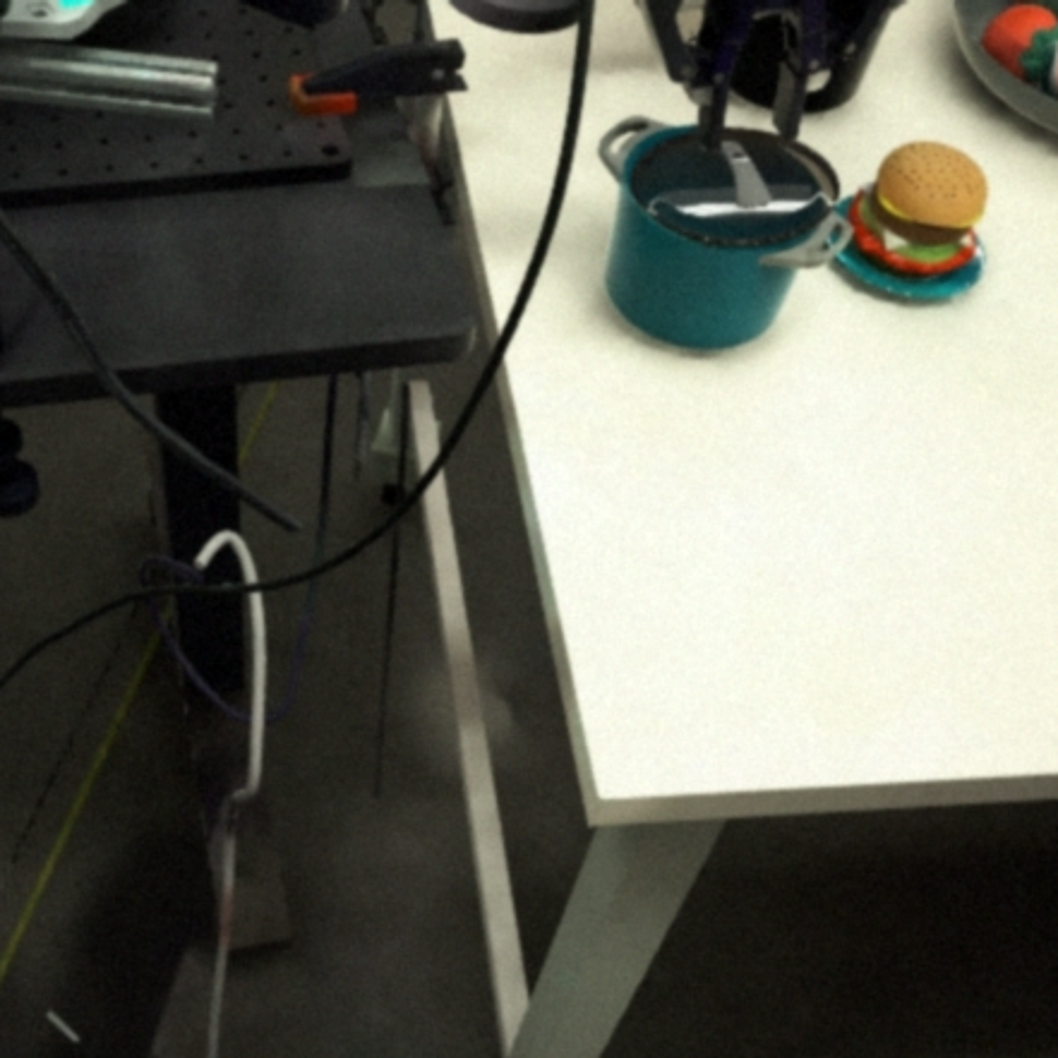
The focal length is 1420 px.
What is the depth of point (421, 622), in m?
1.63
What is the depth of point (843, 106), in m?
0.98
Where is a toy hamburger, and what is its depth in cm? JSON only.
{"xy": [917, 178], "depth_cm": 83.0}
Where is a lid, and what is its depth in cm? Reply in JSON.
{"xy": [776, 209], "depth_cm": 75.2}
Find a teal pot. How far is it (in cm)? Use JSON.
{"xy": [718, 315], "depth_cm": 78.6}
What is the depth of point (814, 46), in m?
0.71
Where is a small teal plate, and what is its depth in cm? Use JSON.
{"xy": [972, 274], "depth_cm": 86.7}
